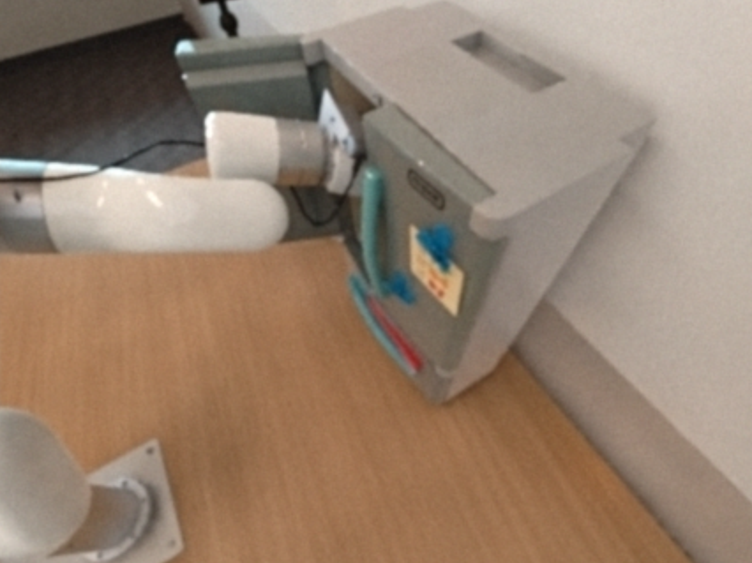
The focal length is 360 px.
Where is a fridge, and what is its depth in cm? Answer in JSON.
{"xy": [535, 131], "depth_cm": 33.3}
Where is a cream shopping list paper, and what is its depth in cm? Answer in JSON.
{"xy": [449, 288], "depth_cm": 39.0}
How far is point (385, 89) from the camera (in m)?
0.380
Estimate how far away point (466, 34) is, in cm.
43.9
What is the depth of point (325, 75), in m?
0.484
